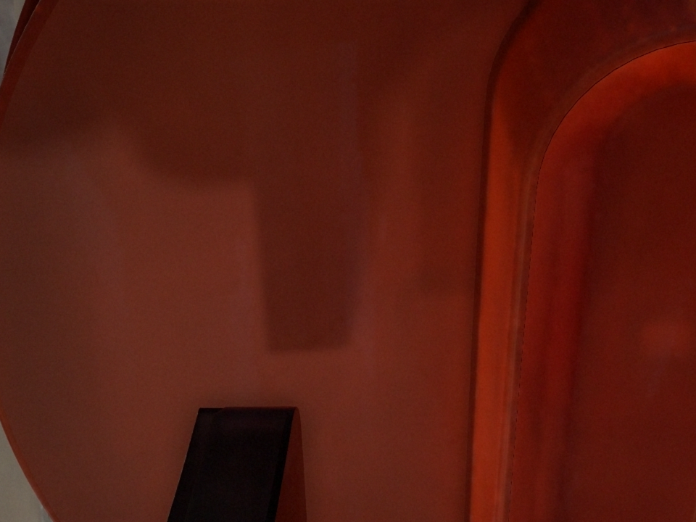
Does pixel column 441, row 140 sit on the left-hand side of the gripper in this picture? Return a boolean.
true
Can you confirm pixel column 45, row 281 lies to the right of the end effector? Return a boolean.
false
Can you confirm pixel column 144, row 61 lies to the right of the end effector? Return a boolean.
false
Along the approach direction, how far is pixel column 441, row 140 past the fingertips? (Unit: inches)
0.6 inches
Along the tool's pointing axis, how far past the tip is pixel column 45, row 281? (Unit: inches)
0.5 inches
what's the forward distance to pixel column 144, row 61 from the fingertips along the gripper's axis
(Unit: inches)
0.5 inches
